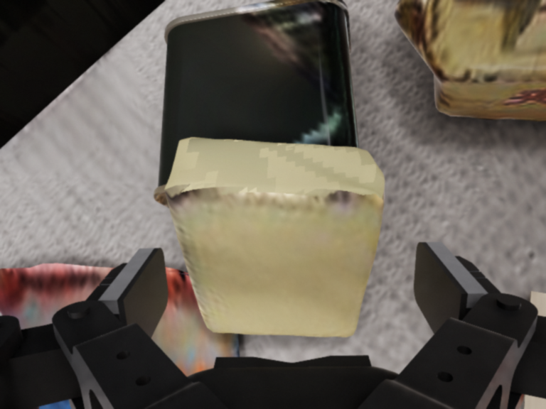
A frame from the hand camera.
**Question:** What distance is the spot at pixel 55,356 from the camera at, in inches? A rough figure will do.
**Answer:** Around 4 inches.

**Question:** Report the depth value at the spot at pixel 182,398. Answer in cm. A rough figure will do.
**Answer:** Around 6 centimeters.

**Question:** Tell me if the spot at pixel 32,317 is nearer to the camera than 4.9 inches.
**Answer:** No.

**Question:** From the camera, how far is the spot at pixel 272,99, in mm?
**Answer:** Around 179 millimeters.

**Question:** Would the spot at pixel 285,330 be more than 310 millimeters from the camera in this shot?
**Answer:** No.

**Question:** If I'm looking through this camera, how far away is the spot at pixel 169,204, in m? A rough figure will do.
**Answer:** Around 0.14 meters.

